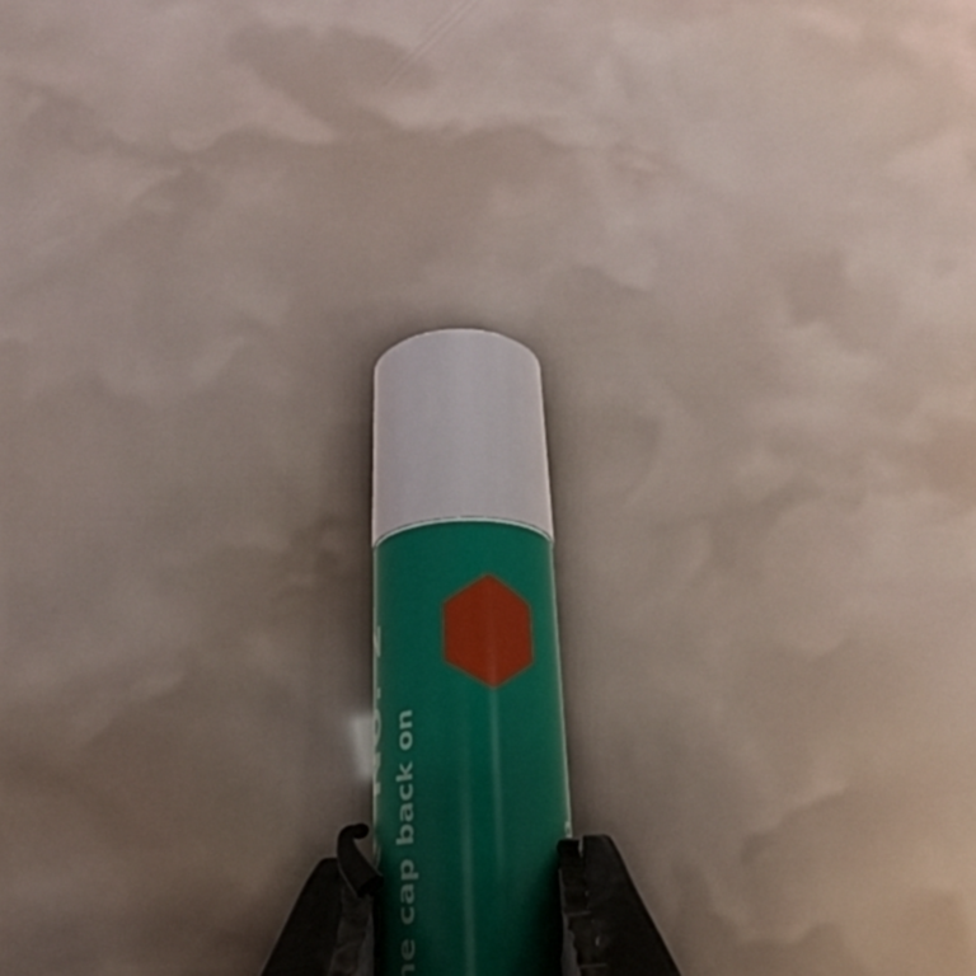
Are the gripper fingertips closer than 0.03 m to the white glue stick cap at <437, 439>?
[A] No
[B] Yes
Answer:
[A] No
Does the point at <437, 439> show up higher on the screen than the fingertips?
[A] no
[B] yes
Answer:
[B] yes
